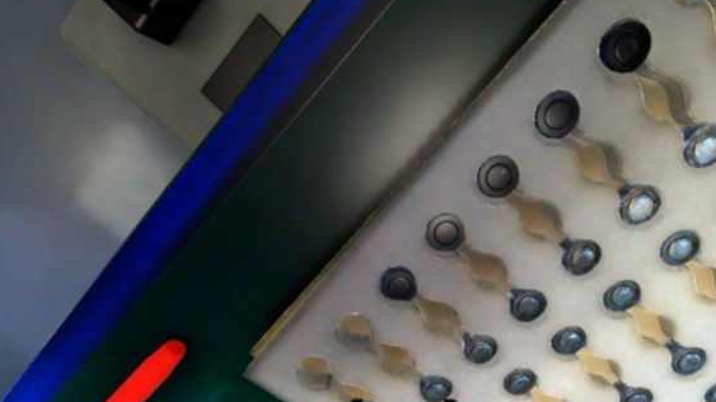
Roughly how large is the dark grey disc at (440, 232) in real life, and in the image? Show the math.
Actual span ≈ 1.2 cm
Edge pixels: (425, 232), (463, 232)
Span in pixels = 463 − 425 = 38 px
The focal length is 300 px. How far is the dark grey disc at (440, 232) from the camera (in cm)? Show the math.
Distance = focal length × actual span ÷ span in pixels = 300 × 1.2 ÷ 38 = 9.5 cm
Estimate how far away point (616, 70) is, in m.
0.082
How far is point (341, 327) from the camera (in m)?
0.110
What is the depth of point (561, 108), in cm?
8.4
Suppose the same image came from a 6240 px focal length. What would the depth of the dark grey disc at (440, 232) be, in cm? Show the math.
Distance = focal length × actual span ÷ span in pixels = 6240 × 1.2 ÷ 38 = 197.1 cm
